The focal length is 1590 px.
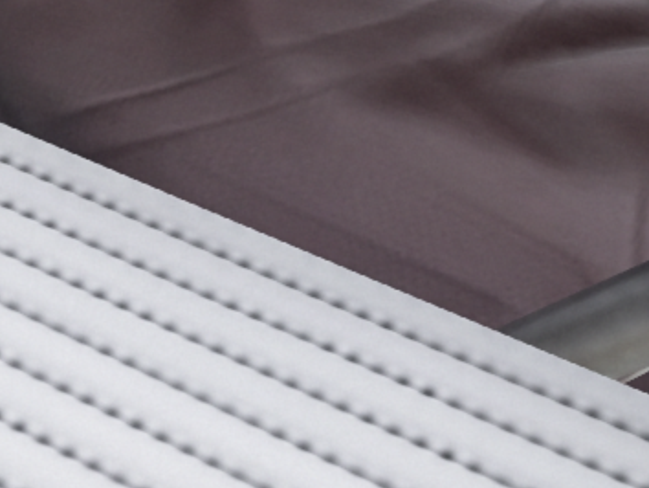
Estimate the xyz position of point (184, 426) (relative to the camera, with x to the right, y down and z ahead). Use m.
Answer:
(-0.019, 0.025, 0.216)

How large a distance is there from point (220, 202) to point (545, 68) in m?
0.111

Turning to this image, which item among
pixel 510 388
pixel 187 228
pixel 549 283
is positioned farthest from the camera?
pixel 549 283

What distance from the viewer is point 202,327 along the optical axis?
231mm

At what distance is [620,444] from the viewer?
0.218m

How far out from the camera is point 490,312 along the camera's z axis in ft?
1.282

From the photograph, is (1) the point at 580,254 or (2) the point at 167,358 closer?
(2) the point at 167,358

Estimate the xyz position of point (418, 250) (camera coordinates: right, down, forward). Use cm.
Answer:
(2.4, 0.2, 41.1)

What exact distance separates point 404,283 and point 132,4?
151 mm

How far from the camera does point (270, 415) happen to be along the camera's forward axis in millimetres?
218

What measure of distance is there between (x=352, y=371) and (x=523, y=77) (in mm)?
258

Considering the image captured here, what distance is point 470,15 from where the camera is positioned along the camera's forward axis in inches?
19.40

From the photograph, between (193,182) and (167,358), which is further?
(193,182)

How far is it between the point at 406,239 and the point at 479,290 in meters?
0.028

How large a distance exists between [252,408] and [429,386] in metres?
0.026

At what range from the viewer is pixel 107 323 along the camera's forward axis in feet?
0.756

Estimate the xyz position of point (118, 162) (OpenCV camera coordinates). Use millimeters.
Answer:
(-58, -23, 445)

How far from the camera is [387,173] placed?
436 mm

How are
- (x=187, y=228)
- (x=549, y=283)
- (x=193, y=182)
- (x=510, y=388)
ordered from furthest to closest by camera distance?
(x=193, y=182)
(x=549, y=283)
(x=187, y=228)
(x=510, y=388)

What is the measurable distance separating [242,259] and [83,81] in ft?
0.783

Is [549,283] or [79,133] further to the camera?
[79,133]

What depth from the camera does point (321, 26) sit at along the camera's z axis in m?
0.493

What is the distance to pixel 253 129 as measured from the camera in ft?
1.484
